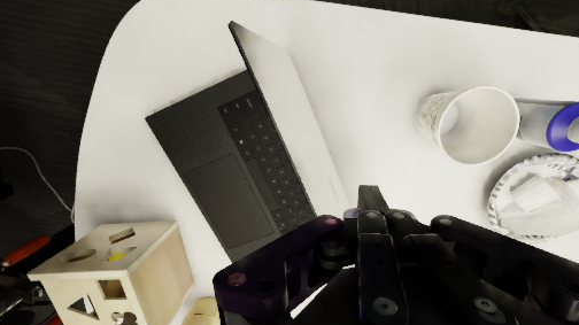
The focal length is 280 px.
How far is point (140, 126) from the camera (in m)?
0.433
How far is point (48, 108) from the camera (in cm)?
115.3
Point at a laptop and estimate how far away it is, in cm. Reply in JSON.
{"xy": [236, 133], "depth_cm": 41.8}
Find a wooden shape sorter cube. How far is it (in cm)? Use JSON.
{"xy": [155, 272], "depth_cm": 42.3}
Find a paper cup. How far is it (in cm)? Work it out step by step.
Pixel: (485, 126)
Edges: (462, 90), (476, 165)
Size in the image = √((476 - 462)² + (165 - 90)²) = 76 px
Actual size ≈ 8.8 cm
Depth = focal length × actual size / size in the image = 280 × 8.8 / 76 = 32.4 cm
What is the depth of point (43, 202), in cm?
131.6
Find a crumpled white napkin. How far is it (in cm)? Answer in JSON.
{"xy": [555, 222], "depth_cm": 43.9}
